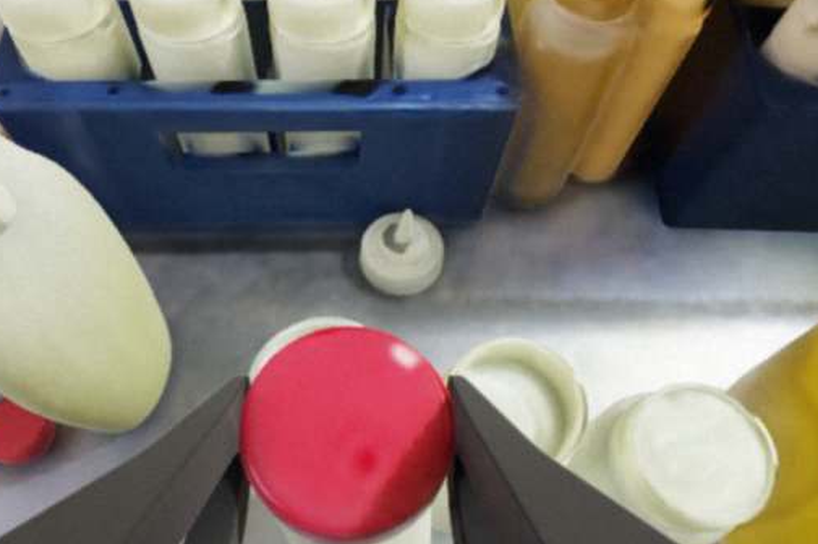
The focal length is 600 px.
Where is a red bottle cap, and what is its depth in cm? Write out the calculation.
Location: (358, 475)
Edges: (270, 358), (425, 513)
Span in pixels = sqrt((425 - 270)**2 + (513 - 358)**2) = 219 px
Actual span ~ 3.8 cm
Depth = focal length * actual span / span in pixels = 600 * 3.8 / 219 = 10.4 cm
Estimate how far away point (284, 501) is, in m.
0.097
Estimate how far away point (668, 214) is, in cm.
41.8
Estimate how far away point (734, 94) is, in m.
0.345
